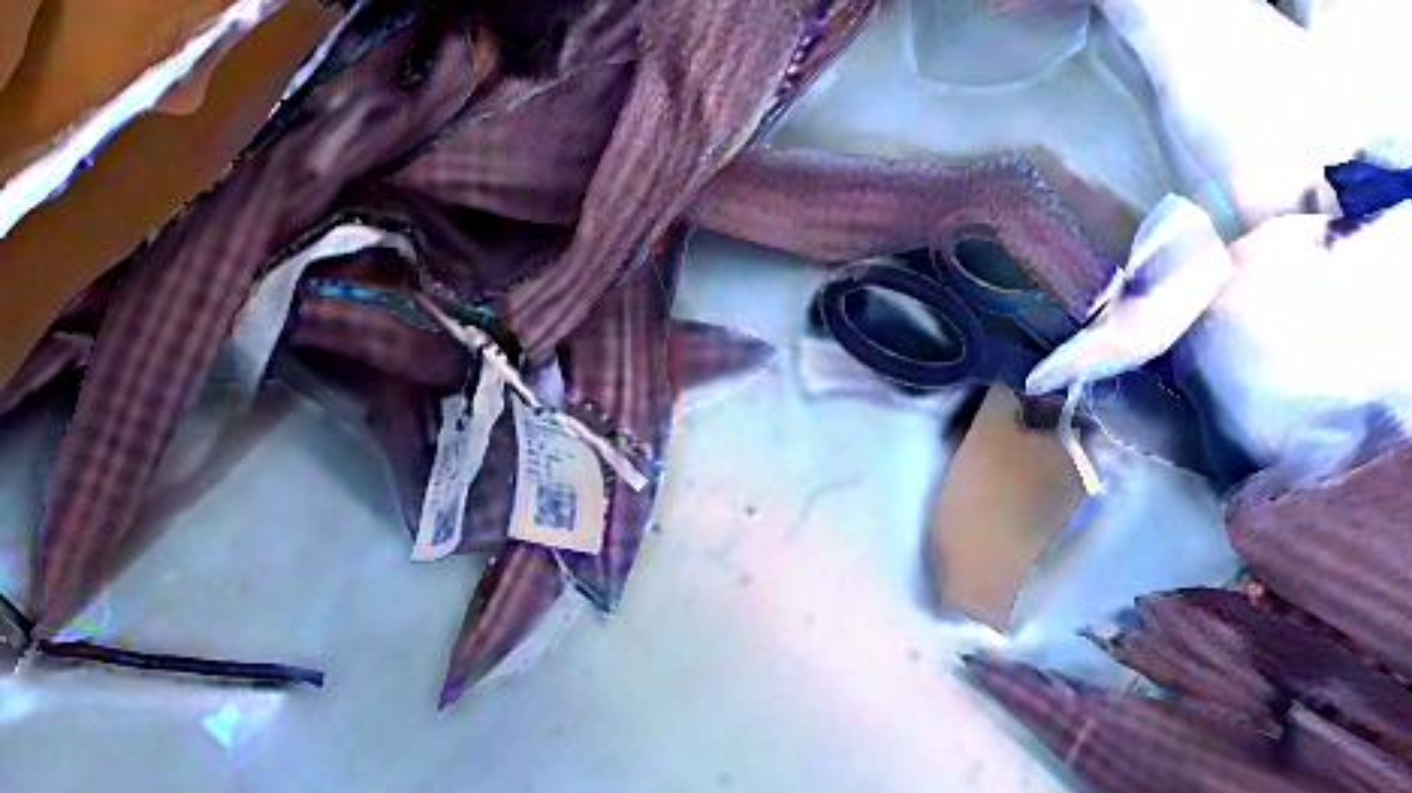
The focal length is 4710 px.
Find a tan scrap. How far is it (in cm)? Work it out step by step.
Position in the image: (1015, 514)
Edges: (949, 608), (1044, 428)
Apparent size = sqrt((1044 - 949)^2 + (608 - 428)^2) = 204 px
Actual size: about 8.5 cm
Distance = focal length * actual size / apparent size = 4710 * 8.5 / 204 = 196.2 cm
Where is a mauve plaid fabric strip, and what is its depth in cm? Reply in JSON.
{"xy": [360, 107], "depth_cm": 191.3}
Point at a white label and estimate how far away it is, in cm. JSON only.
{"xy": [574, 483], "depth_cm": 191.5}
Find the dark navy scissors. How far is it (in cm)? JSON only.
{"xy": [1003, 366], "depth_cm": 195.4}
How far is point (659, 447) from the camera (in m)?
1.932
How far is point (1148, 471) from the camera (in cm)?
196.0
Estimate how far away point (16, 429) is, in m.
1.935
